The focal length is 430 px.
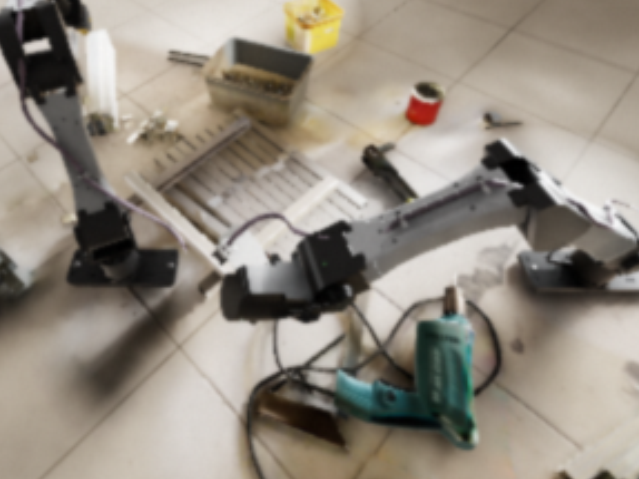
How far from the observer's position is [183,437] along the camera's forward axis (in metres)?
0.66

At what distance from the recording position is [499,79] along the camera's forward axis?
1.14 m

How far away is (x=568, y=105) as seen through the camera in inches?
43.42

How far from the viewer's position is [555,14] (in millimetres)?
1313

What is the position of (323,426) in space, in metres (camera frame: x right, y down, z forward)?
(-0.013, 0.249, 0.682)

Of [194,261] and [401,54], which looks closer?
[194,261]

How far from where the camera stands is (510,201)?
19.11 inches

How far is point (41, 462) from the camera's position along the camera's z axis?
2.007 feet

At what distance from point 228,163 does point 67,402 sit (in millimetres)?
512

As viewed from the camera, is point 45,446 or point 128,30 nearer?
point 45,446

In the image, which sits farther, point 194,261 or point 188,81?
point 188,81

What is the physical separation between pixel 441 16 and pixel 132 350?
4.008ft

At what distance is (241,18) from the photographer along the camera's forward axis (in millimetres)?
1214

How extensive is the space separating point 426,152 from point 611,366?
1.518 feet

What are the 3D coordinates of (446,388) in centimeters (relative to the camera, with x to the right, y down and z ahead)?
(15.0, 18.4, 67.5)

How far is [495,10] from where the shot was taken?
1311mm

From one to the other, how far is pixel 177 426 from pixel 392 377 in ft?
1.08

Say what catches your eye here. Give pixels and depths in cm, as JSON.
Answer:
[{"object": "teal electric drill", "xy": [437, 350], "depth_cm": 70.1}, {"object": "aluminium profile", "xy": [608, 444], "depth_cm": 71.5}]
